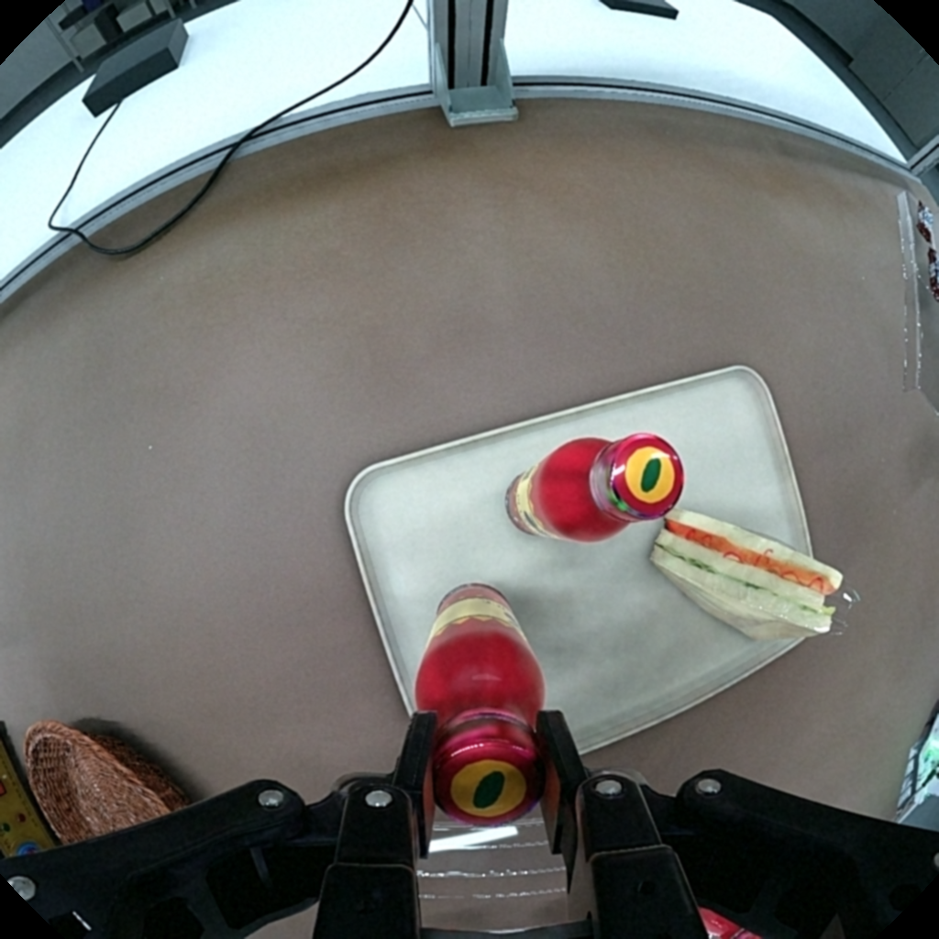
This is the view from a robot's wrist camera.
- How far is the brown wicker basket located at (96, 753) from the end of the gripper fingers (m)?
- About 0.390 metres
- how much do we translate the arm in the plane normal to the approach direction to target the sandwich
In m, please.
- Right by 0.193 metres and up by 0.007 metres
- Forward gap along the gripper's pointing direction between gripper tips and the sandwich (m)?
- About 0.130 metres
